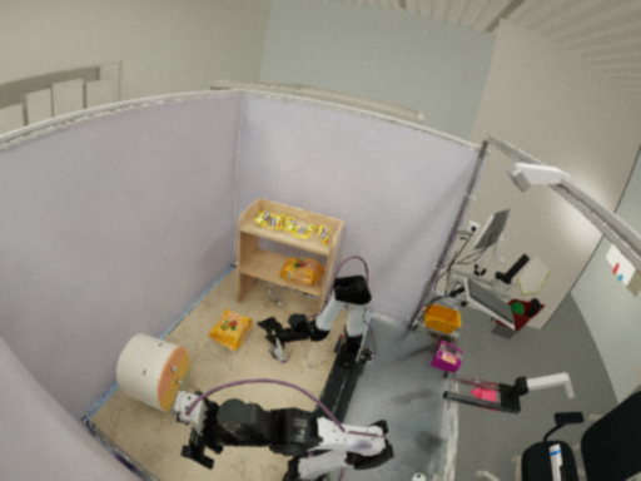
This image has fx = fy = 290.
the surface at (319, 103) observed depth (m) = 1.055
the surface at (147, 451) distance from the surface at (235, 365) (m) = 0.508
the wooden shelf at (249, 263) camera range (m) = 1.283
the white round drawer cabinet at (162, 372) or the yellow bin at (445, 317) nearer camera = white round drawer cabinet
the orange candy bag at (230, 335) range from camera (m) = 1.096
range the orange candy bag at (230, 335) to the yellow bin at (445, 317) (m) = 1.134
